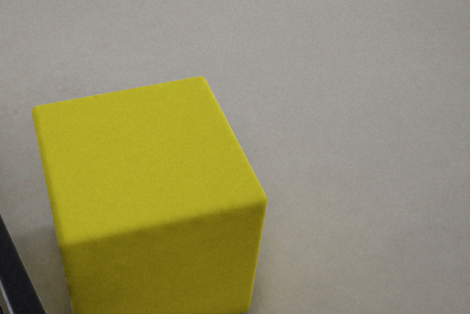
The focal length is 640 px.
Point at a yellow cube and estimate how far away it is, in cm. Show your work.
Location: (192, 234)
Edges: (55, 229), (261, 187)
Size in the image = sqrt((261 - 55)^2 + (229 - 187)^2) = 210 px
Real size ≈ 6.0 cm
Depth = focal length * real size / size in the image = 640 * 6.0 / 210 = 18.3 cm
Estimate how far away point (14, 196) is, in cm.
26.5
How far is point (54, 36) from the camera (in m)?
0.34
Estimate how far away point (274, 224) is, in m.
0.25
